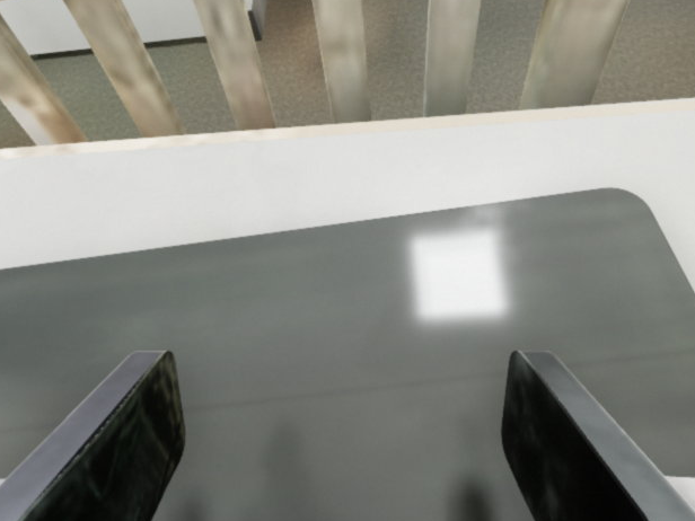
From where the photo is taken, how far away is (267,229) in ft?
0.548

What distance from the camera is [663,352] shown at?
110 millimetres

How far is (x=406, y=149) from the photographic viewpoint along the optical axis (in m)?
0.179

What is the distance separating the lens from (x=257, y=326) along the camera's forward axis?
0.126 meters

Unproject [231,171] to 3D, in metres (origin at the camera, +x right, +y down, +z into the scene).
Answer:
(-0.051, -0.039, 0.183)

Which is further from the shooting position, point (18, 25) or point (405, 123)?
point (18, 25)

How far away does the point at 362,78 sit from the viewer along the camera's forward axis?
0.251 meters

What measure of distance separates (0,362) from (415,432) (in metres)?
0.128

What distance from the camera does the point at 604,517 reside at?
0.150ft

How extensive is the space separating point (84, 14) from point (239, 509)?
0.247 meters

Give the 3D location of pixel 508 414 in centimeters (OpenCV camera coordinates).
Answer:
(3.0, 2.8, 7.6)

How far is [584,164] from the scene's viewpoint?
0.542 ft

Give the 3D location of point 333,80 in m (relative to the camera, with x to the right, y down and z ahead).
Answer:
(-0.009, -0.109, 0.252)

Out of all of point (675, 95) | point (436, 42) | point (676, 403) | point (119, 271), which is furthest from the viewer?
point (675, 95)

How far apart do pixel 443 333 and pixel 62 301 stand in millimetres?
123

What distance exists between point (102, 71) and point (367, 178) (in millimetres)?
1682

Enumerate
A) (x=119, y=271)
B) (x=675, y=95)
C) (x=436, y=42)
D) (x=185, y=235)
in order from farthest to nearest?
1. (x=675, y=95)
2. (x=436, y=42)
3. (x=185, y=235)
4. (x=119, y=271)

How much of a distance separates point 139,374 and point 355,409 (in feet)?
0.205

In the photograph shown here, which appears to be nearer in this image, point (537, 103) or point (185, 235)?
point (185, 235)

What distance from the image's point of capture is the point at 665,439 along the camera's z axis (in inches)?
3.95

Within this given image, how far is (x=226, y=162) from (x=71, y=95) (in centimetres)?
160.9

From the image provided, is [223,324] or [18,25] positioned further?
[18,25]

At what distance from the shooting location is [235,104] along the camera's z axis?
0.854 feet
